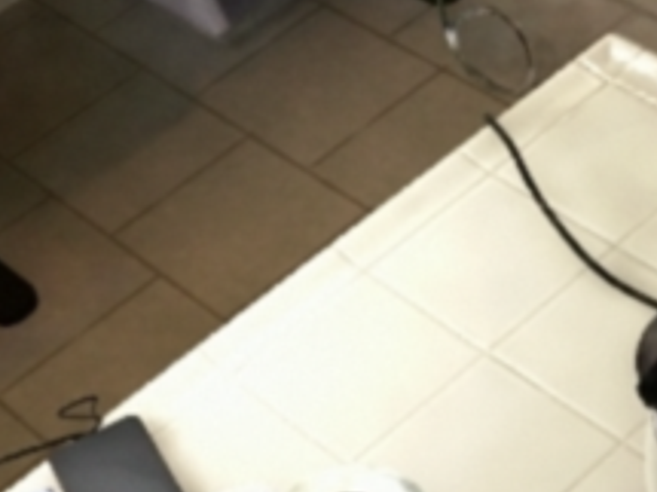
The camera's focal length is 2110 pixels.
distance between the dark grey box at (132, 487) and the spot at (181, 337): 1.49 m
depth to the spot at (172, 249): 3.33 m
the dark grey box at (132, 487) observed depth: 1.69 m
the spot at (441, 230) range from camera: 1.84 m
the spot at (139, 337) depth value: 3.20 m
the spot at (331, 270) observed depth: 1.84 m
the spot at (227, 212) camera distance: 3.36 m
